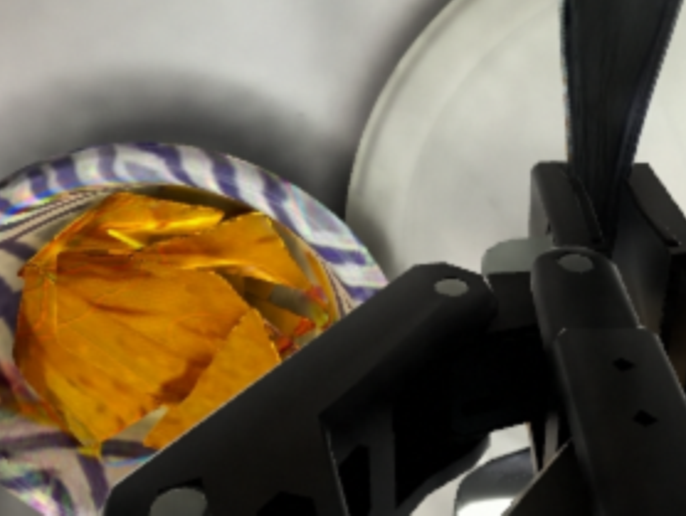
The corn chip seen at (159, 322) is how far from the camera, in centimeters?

Approximately 28 cm

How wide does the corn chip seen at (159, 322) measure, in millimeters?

Approximately 57 mm

